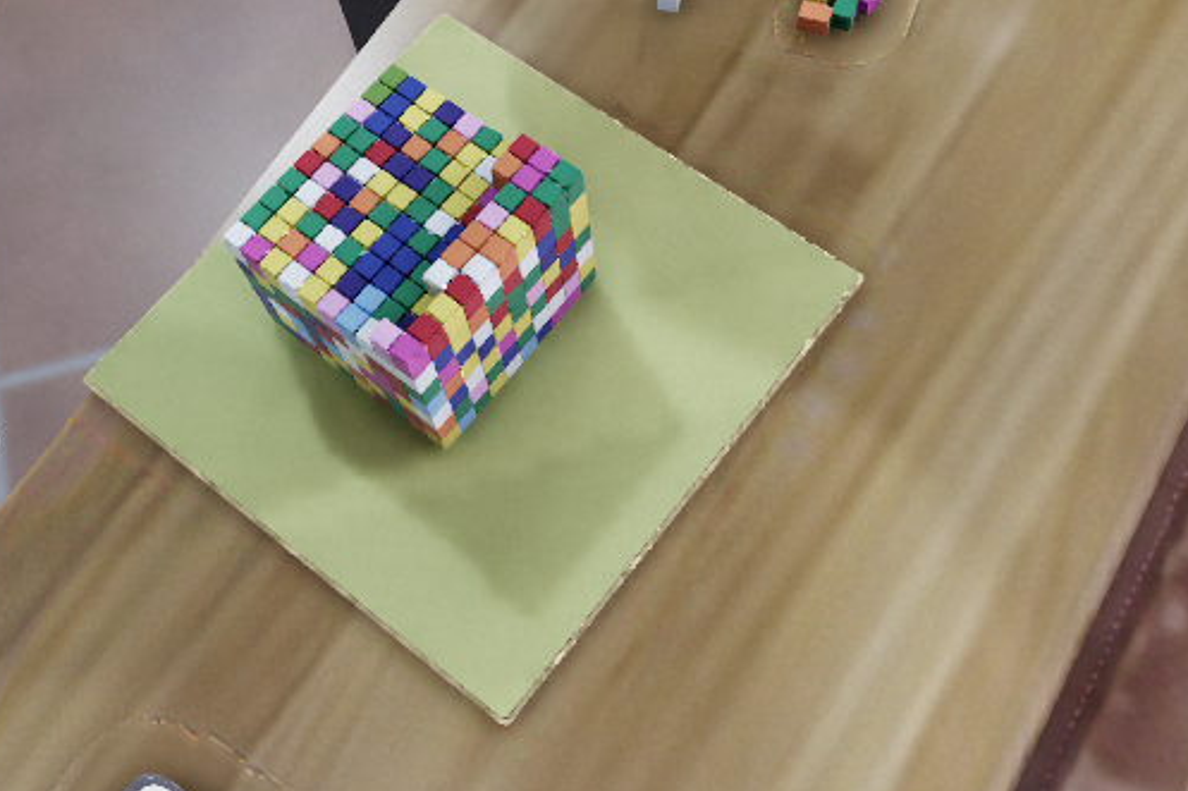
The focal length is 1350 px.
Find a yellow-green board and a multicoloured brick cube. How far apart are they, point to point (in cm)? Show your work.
Yellow-green board: at (565, 512), depth ~ 43.4 cm
Multicoloured brick cube: at (395, 221), depth ~ 41.5 cm
Gap across the image ~ 10.5 cm
Depth gap = 43.4 - 41.5 = 1.9 cm
Distance = sqrt(gap across the image**2 + depth gap**2) = sqrt(10.5**2 + 1.9**2) = 10.7 cm
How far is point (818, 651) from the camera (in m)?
0.415
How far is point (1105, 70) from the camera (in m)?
0.489
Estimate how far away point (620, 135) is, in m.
0.488
